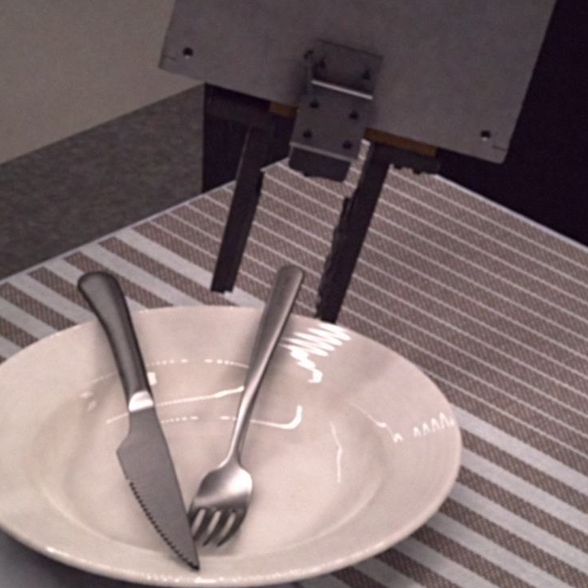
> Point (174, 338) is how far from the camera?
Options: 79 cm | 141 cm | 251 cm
141 cm
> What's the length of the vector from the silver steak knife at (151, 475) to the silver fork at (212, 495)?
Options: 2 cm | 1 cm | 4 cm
4 cm
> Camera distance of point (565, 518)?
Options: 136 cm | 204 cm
136 cm
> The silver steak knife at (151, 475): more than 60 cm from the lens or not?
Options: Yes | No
Yes
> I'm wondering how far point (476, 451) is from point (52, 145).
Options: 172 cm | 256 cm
172 cm
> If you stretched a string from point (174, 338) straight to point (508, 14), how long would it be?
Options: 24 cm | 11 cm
24 cm
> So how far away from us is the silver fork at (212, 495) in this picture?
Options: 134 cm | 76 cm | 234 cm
134 cm
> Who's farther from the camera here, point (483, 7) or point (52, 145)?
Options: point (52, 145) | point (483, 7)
point (52, 145)
